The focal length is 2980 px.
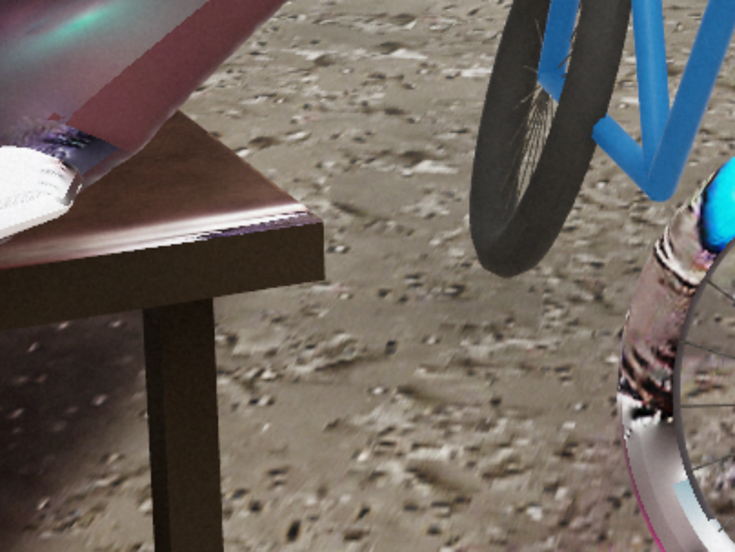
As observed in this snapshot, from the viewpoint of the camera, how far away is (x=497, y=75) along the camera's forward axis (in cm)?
289.9

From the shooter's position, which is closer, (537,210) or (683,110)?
(683,110)

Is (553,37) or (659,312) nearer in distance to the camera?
(659,312)

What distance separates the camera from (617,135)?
2.525 meters

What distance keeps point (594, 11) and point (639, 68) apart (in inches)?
6.59

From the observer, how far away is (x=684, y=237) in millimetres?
2026

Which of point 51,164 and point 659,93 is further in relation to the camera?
point 659,93

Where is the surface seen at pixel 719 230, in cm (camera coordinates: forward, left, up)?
(201.8, -23.8, 3.1)

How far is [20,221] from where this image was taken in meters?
1.660

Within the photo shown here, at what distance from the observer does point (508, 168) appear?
9.410 ft

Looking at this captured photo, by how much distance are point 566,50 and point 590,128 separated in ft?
0.525

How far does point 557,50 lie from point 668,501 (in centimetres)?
76.0

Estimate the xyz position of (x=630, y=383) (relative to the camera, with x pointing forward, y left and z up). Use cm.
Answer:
(205.0, -18.1, -7.4)

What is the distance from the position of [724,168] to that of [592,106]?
54.8cm

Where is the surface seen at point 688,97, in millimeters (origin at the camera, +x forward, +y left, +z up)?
(2300, -248, 138)

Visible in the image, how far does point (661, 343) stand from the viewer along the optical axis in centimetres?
204.1

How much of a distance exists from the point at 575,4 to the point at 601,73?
4.94 inches

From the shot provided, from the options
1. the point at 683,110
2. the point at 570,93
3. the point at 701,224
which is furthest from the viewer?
the point at 570,93

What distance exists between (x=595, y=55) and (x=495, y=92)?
1.125 feet

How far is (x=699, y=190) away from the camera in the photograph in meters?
2.033

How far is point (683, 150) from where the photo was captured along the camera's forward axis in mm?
2359

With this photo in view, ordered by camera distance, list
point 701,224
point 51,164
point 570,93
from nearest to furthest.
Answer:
point 51,164, point 701,224, point 570,93

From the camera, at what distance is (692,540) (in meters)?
2.026
